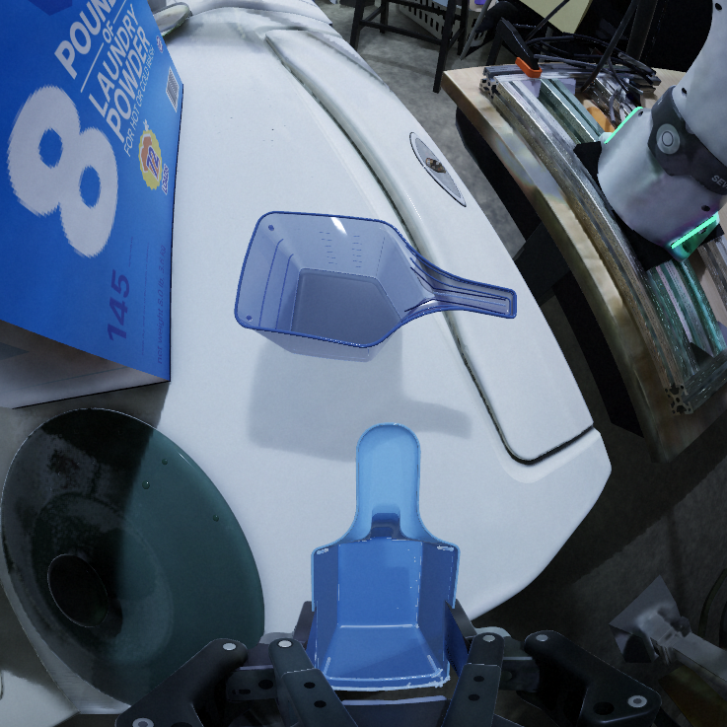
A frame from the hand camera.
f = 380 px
1. what is distance of the blue scoop at (308, 284) to the camera
A: 23.4 cm B: 36.9 cm
A
2. what is distance of the spot at (73, 64) to the camera
A: 15.1 cm B: 10.5 cm C: 21.9 cm D: 7.2 cm
B
3. what is distance of the dark green round lid at (115, 577) to the camera
A: 18.9 cm B: 6.8 cm C: 11.4 cm D: 31.5 cm
A
